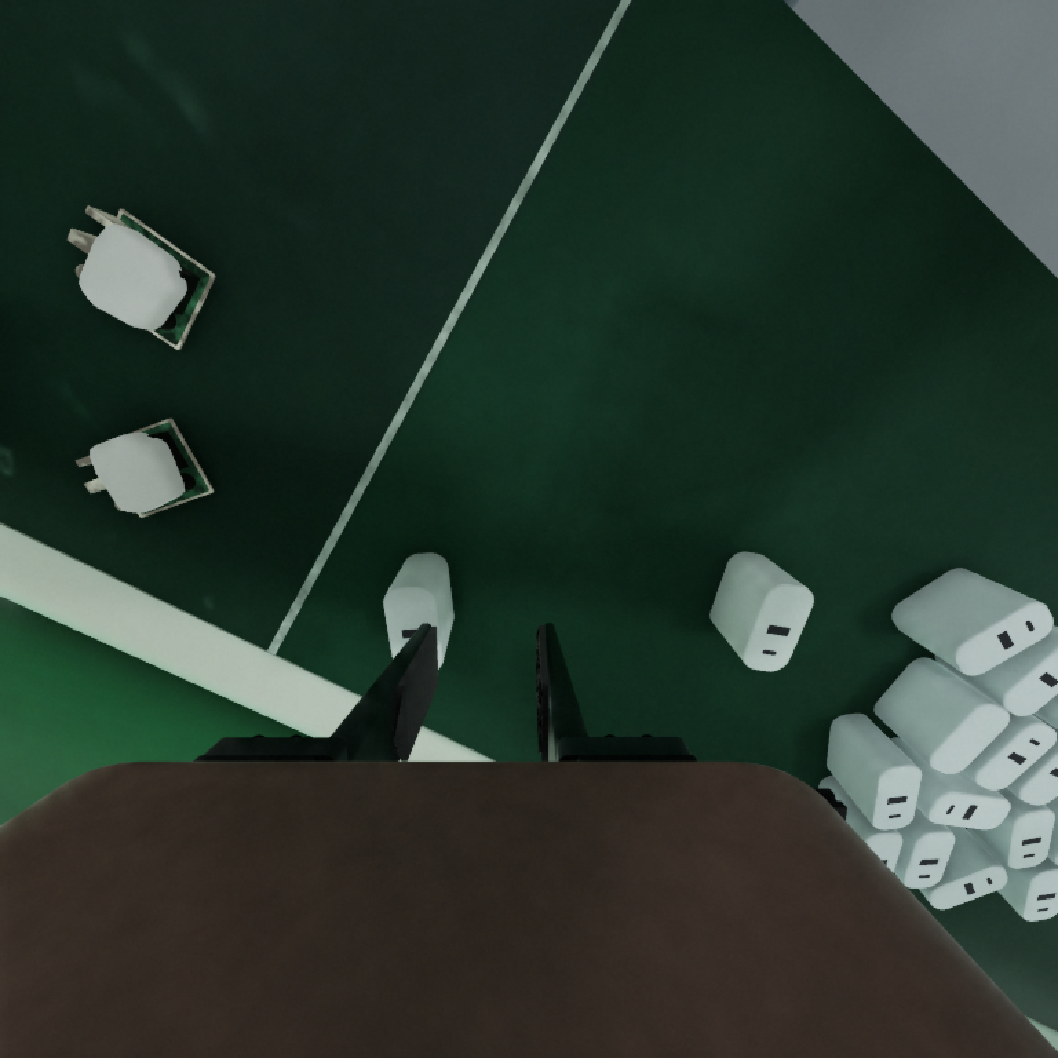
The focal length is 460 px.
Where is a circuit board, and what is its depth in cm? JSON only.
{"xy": [154, 291], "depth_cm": 18.4}
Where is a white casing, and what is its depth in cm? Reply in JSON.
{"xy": [952, 626], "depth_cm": 23.5}
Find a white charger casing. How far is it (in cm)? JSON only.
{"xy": [759, 608], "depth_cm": 21.8}
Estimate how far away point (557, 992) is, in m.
0.045
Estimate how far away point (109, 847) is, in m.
0.062
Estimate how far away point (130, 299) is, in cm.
18.4
